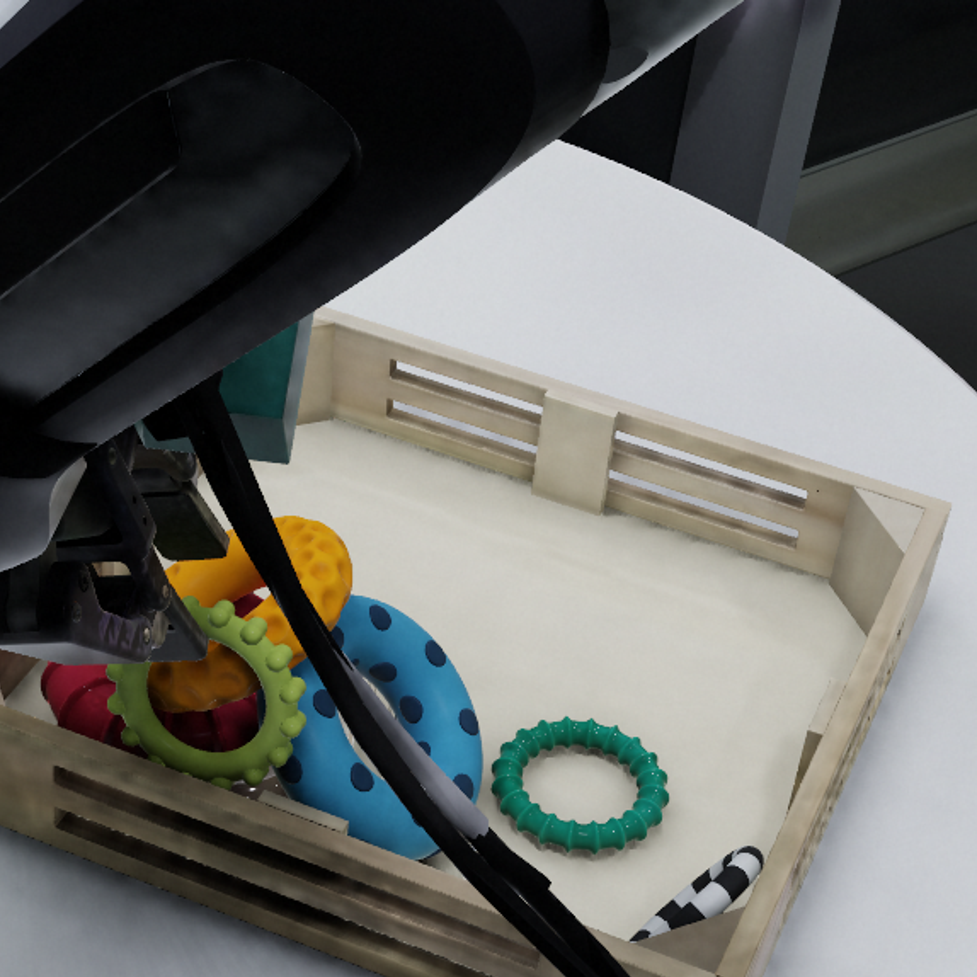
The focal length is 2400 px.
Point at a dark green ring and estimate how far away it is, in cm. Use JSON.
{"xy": [518, 753], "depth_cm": 86.9}
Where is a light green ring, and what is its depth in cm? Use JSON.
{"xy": [276, 727], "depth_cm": 78.0}
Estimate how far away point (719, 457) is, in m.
0.96
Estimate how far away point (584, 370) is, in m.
1.08
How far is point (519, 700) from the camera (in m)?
0.91
